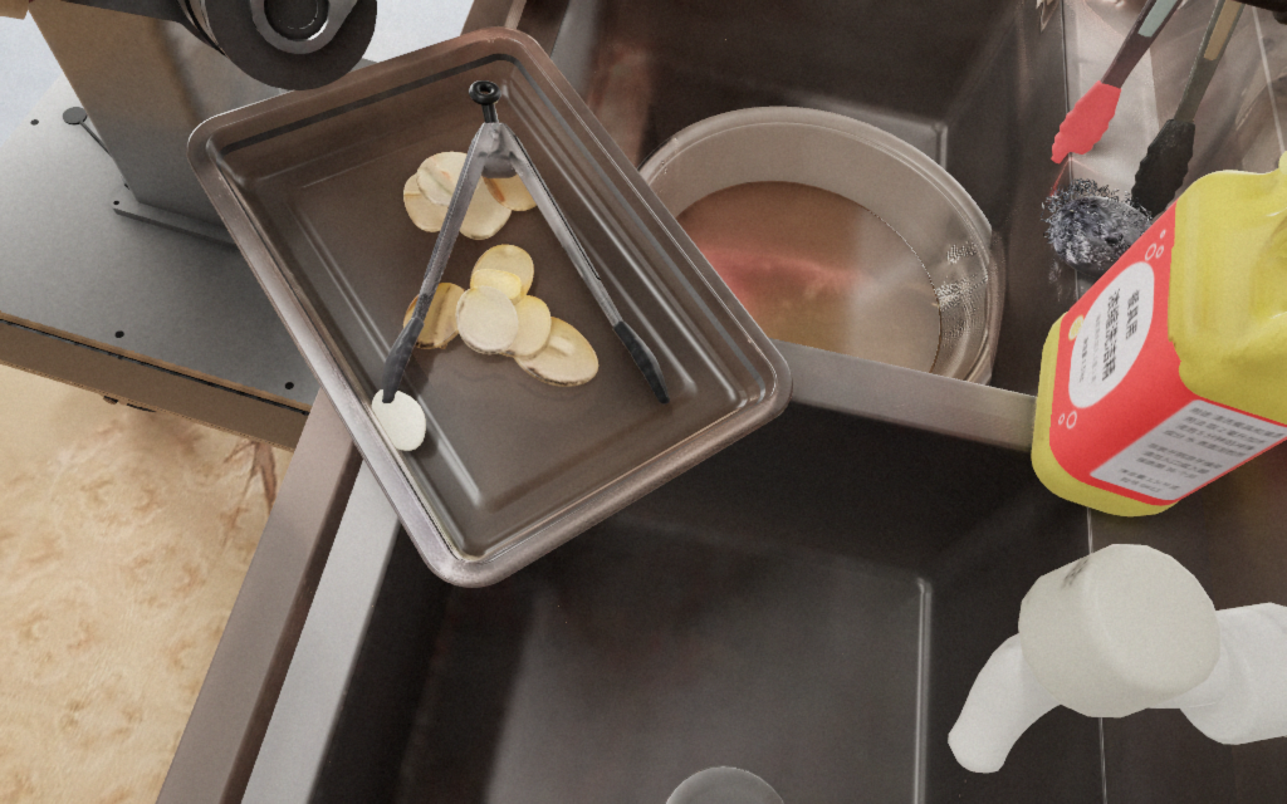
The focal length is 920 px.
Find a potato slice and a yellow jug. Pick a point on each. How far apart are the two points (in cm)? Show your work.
Potato slice: at (495, 310), depth ~ 58.0 cm
Yellow jug: at (1160, 368), depth ~ 47.3 cm
Gap across the image ~ 35.9 cm
Depth gap = 58.0 - 47.3 = 10.7 cm
Straight-line distance = sqrt(gap across the image**2 + depth gap**2) = sqrt(35.9**2 + 10.7**2) = 37.5 cm
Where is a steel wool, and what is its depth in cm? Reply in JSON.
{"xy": [1084, 235], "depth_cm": 66.6}
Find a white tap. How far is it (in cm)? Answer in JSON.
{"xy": [1150, 632], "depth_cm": 24.4}
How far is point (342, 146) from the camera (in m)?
0.631
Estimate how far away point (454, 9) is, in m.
1.903
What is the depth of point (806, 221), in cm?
93.1
